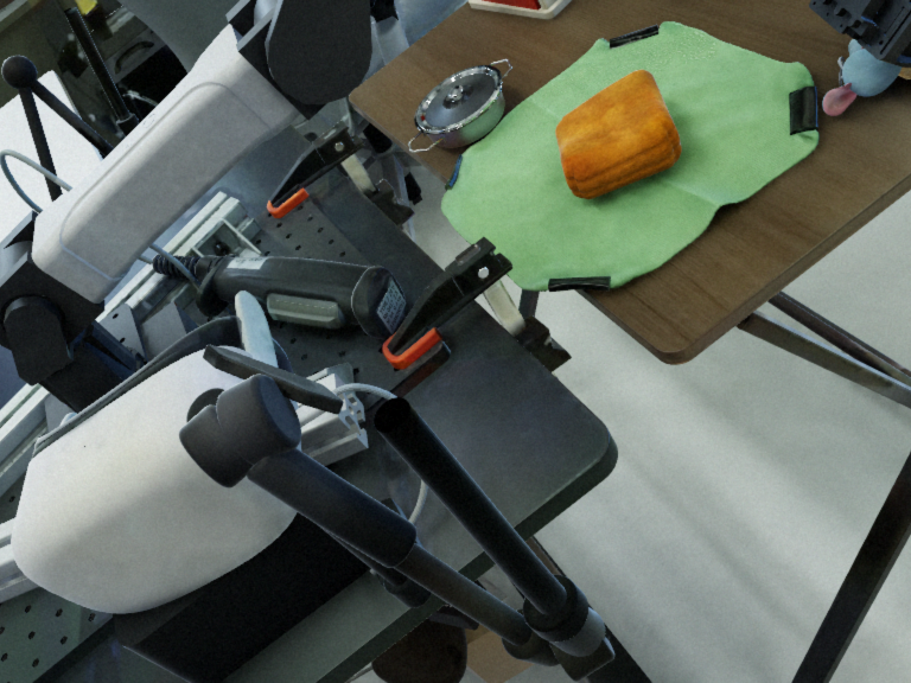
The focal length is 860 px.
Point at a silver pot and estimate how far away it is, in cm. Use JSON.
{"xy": [482, 126], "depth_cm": 86.8}
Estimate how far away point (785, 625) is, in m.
1.12
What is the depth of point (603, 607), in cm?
125.0
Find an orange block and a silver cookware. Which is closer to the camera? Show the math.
Orange block: at (615, 151), depth ≈ 69.8 cm
Silver cookware: at (465, 96), depth ≈ 88.1 cm
Comparison: 69.8 < 88.1
Closer: orange block
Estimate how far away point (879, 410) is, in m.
1.24
